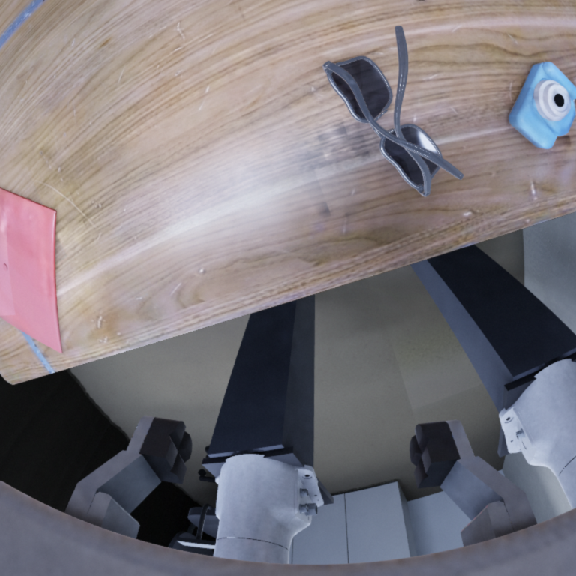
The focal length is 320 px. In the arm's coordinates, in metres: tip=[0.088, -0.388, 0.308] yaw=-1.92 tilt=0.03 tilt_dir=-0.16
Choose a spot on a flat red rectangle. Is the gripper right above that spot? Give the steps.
Flat red rectangle: at (31, 242)
Where the gripper would land: (310, 234)
Offset right in the image ≈ -0.354 m
Offset up in the image ≈ 0.011 m, ignoring height (the point only appears below the landing spot because of the viewpoint)
Image right, in the arm's axes = (cos(yaw), sin(yaw)) = (cos(-1.92), sin(-1.92)) = (-0.342, -0.940)
Image up, in the arm's axes = (-sin(yaw), cos(yaw)) = (0.940, -0.342)
Move = offset right × image right + offset up × image up = -0.354 × (-0.342, -0.940) + 0.011 × (0.940, -0.342) = (0.131, 0.329) m
Target = tip + move = (0.088, -0.388) + (0.131, 0.329) = (0.219, -0.059) m
Distance to move = √(0.131² + 0.329²) = 0.354 m
Lined up (within 0.02 m)? 0.354 ≥ 0.02, so no
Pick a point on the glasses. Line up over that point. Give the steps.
Glasses: at (411, 159)
Where the gripper would land: (310, 234)
Offset right in the image ≈ 0.091 m
Offset up in the image ≈ 0.074 m
Image right, in the arm's axes = (cos(yaw), sin(yaw)) = (cos(-1.92), sin(-1.92)) = (-0.342, -0.940)
Image up, in the arm's axes = (-sin(yaw), cos(yaw)) = (0.940, -0.342)
Move = offset right × image right + offset up × image up = 0.091 × (-0.342, -0.940) + 0.074 × (0.940, -0.342) = (0.038, -0.111) m
Target = tip + move = (0.088, -0.388) + (0.038, -0.111) = (0.126, -0.499) m
Distance to move = √(0.038² + (-0.111)²) = 0.117 m
Lined up to begin with (within 0.02 m)? 0.117 ≥ 0.02, so no
